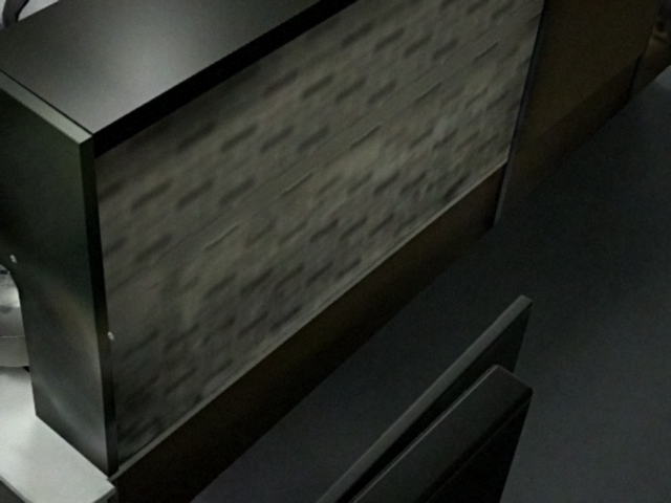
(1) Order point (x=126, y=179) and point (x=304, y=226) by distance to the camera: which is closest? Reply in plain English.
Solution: Looking at point (x=126, y=179) and point (x=304, y=226), what sits nearer the lens is point (x=126, y=179).
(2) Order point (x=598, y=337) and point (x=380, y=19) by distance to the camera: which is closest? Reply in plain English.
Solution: Looking at point (x=598, y=337) and point (x=380, y=19), what sits nearer the lens is point (x=380, y=19).
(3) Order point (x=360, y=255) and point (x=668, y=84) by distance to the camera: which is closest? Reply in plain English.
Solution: Looking at point (x=360, y=255) and point (x=668, y=84), what sits nearer the lens is point (x=360, y=255).
